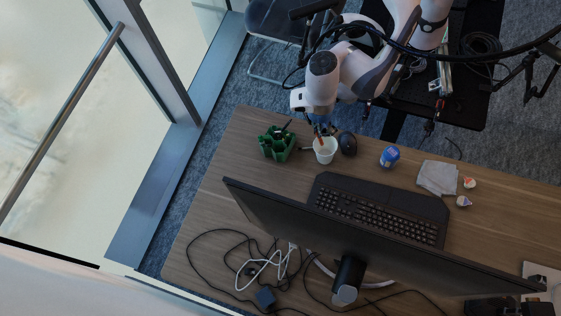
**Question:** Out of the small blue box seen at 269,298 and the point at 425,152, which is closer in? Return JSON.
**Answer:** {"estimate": "small blue box seen at 269,298"}

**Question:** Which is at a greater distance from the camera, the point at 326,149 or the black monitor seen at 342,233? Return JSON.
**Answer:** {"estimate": "point at 326,149"}

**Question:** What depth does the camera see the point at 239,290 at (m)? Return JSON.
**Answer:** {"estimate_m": 1.26}

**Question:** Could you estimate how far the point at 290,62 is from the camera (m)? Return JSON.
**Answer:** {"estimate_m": 2.57}

